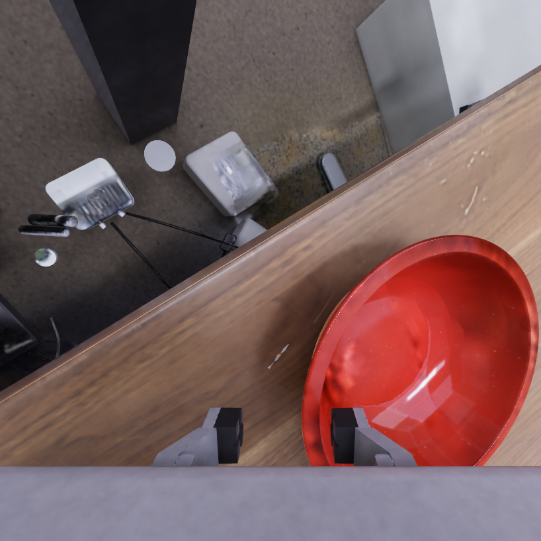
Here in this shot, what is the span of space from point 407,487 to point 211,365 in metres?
0.123

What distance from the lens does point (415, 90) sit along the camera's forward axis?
979mm

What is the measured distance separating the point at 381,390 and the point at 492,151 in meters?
0.188

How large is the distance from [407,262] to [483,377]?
0.133m

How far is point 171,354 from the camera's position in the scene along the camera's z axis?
0.580 ft

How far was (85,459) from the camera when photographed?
171 mm

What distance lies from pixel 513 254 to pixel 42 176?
102.6 cm

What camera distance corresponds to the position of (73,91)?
34.87 inches

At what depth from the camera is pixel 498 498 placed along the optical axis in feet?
0.263

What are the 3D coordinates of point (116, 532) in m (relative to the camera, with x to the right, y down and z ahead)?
(-0.038, 0.065, 0.078)

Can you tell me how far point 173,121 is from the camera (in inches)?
36.84

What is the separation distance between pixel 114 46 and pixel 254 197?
1.730 feet

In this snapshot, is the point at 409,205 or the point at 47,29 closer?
the point at 409,205

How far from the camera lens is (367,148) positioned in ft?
3.791

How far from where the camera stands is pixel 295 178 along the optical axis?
1.091 m

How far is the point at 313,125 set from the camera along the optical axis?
1.085 m

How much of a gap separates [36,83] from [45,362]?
717mm

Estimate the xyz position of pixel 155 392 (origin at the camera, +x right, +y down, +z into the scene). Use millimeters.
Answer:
(-62, 67, 177)

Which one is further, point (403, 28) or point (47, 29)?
point (403, 28)

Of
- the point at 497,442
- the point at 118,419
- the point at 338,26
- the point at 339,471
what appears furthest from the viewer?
the point at 338,26

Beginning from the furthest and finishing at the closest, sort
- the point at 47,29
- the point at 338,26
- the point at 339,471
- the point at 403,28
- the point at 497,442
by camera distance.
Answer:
the point at 338,26 → the point at 403,28 → the point at 47,29 → the point at 497,442 → the point at 339,471

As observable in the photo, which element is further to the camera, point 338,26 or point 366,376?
point 338,26

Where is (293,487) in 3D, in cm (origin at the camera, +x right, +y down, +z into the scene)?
(0.7, 6.2, 8.8)
